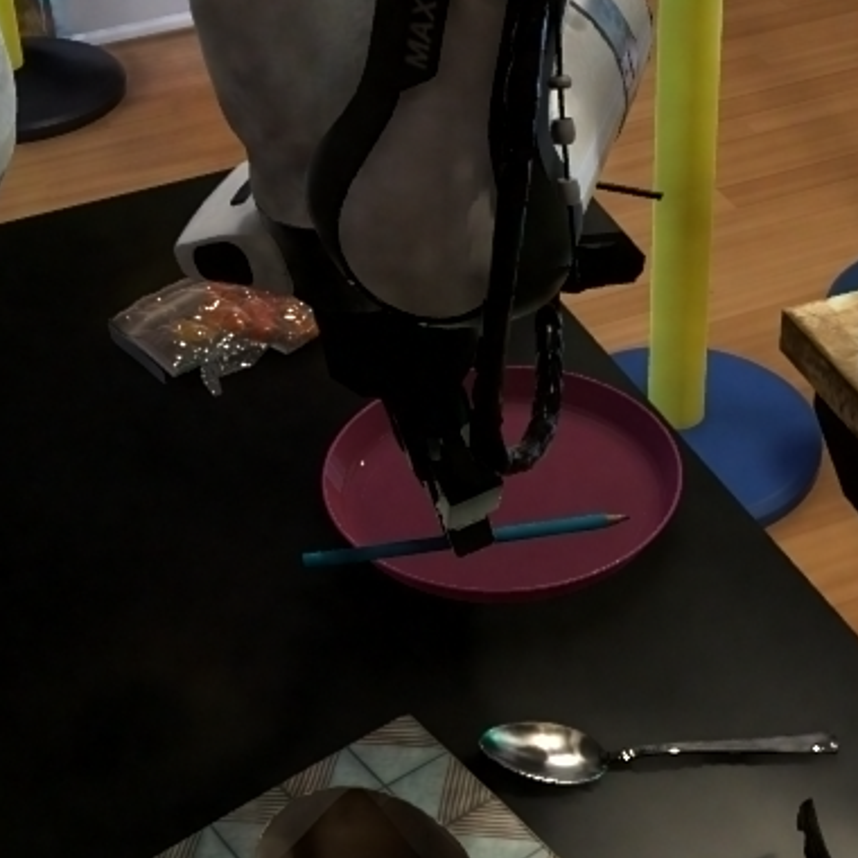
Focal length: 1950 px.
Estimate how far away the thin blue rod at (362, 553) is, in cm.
98.8
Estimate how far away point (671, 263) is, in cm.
207.3
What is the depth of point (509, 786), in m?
0.864
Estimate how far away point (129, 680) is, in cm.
92.6
